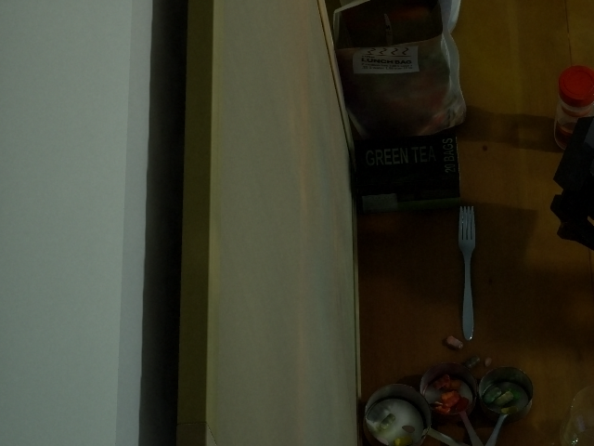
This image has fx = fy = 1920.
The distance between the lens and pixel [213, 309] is 129 centimeters.
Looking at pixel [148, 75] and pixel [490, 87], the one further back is pixel [490, 87].
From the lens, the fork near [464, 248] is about 250 centimeters away.
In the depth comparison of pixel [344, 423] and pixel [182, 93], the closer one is pixel [182, 93].
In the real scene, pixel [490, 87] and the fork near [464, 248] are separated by 26 centimeters, point to point.
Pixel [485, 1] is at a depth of 270 centimeters.
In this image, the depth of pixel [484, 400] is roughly 240 centimeters.
